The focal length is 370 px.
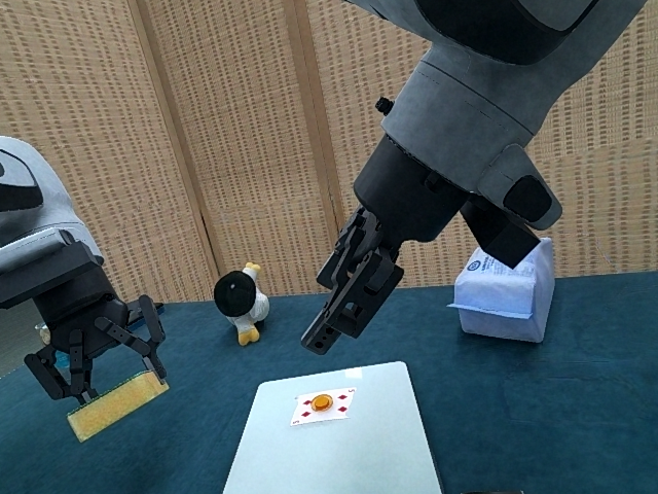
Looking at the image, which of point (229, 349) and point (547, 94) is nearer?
point (547, 94)

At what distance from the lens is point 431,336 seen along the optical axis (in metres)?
0.60

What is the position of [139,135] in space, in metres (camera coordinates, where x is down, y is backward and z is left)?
(-0.340, -1.124, 0.579)

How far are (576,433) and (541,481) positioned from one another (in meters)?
0.07

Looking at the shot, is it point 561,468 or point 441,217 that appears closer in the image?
point 441,217

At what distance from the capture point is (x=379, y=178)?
0.24 m

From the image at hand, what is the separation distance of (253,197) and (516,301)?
0.91 m

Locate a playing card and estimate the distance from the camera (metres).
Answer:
(340, 407), 0.475 metres

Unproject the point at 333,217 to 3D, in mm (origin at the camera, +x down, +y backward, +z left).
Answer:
(-90, -1131, -14)

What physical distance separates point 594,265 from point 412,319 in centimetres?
58.8

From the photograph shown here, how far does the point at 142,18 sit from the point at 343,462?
1333 millimetres

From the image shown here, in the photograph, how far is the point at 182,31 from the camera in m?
1.11

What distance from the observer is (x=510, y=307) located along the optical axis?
1.644 feet

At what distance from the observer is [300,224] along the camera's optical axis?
1.19m

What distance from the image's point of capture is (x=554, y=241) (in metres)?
0.95

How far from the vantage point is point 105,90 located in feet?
3.42

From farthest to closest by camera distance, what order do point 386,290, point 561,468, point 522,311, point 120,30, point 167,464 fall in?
point 120,30 > point 522,311 > point 167,464 > point 561,468 > point 386,290

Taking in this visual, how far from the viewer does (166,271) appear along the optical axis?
46.70 inches
